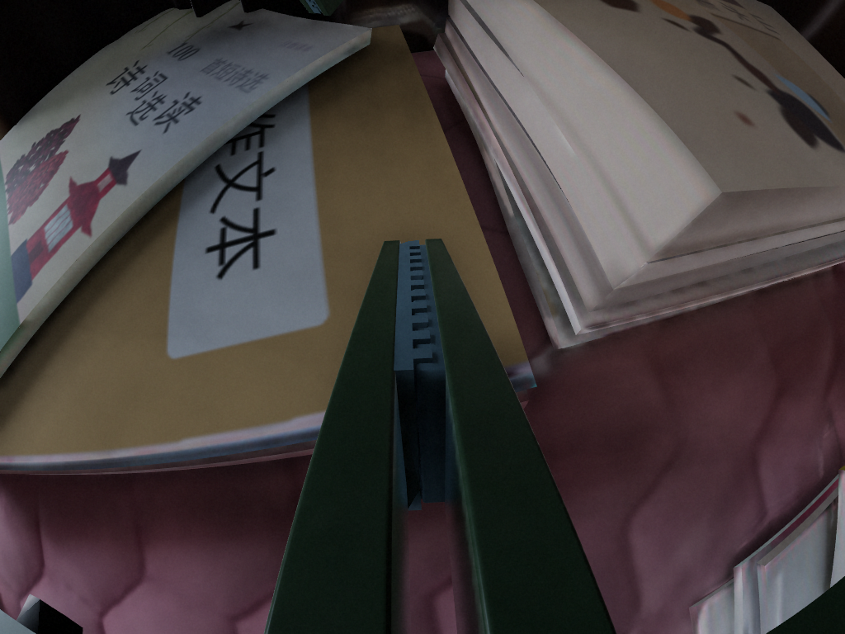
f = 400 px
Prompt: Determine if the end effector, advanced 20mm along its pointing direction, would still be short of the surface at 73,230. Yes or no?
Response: Yes.

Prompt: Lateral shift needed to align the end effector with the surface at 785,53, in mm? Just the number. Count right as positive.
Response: 157

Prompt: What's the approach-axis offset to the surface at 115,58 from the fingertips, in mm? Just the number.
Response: 145

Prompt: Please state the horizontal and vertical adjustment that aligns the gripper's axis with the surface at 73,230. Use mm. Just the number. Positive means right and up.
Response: -132, 15

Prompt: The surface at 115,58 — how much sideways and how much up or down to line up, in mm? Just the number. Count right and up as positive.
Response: -188, 109

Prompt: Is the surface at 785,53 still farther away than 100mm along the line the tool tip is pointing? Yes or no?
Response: No.

